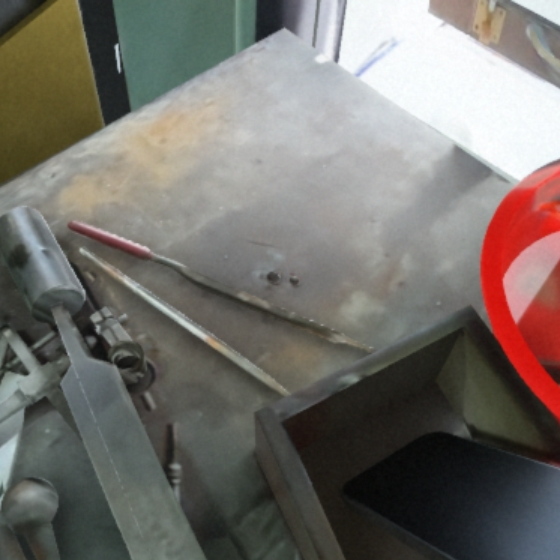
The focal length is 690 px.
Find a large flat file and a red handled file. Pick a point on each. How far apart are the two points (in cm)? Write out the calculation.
Large flat file: at (135, 470), depth ~ 31.3 cm
Red handled file: at (120, 242), depth ~ 41.4 cm
Difference in the image plane ~ 11.2 cm
Depth difference = 41.4 - 31.3 = 10.1 cm
Straight-line distance = sqrt(difference in the image plane**2 + depth difference**2) = sqrt(11.2**2 + 10.1**2) = 15.1 cm
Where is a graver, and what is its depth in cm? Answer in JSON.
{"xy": [21, 503], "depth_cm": 31.8}
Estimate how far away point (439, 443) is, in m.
0.32
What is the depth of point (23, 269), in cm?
38.0
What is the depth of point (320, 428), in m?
0.33
